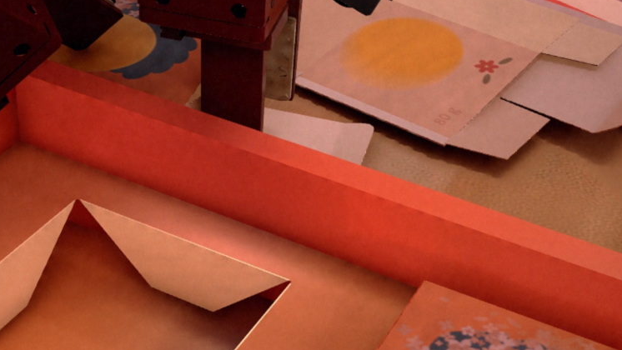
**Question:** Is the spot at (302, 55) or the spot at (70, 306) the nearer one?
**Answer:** spot at (70, 306)

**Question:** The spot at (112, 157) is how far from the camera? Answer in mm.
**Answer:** 422

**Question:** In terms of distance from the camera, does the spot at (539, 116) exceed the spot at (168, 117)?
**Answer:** yep

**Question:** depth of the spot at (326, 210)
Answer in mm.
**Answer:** 388

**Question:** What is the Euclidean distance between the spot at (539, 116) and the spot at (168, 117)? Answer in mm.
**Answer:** 190

